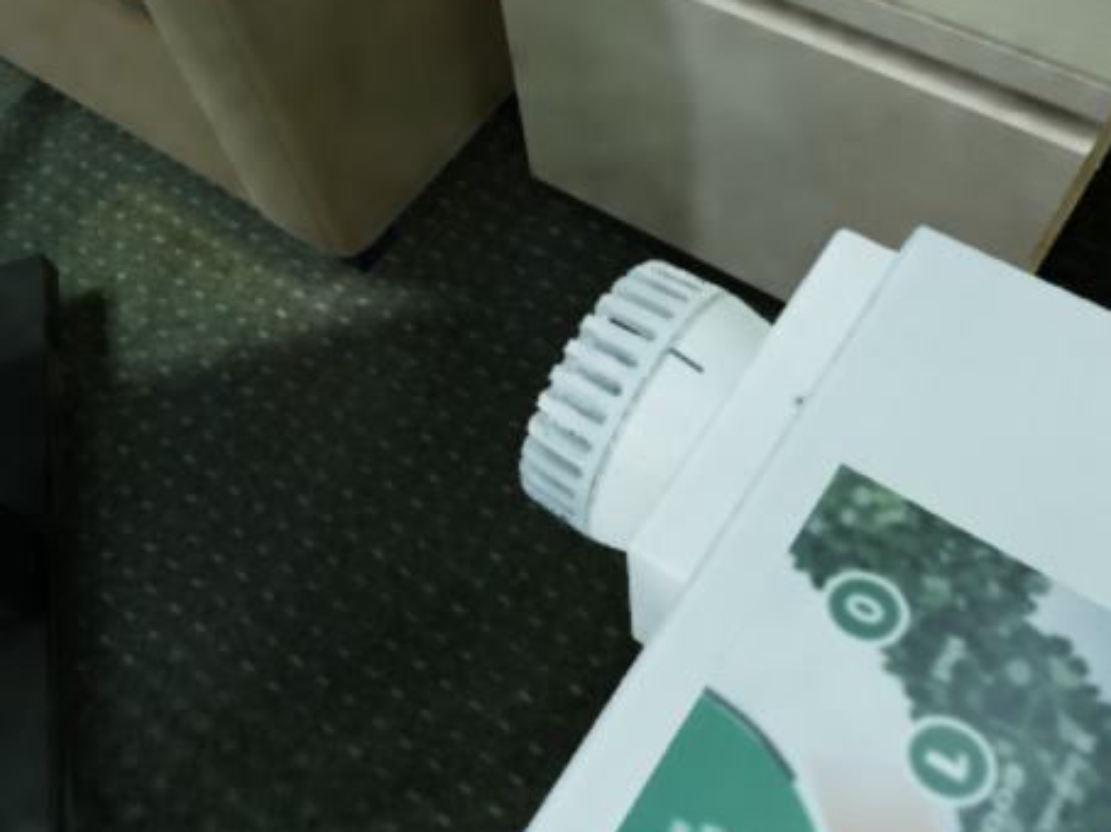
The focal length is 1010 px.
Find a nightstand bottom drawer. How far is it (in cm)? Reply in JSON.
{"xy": [806, 116], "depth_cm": 60.6}
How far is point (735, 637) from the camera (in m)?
0.153
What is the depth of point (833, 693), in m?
0.148
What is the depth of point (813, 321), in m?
0.183
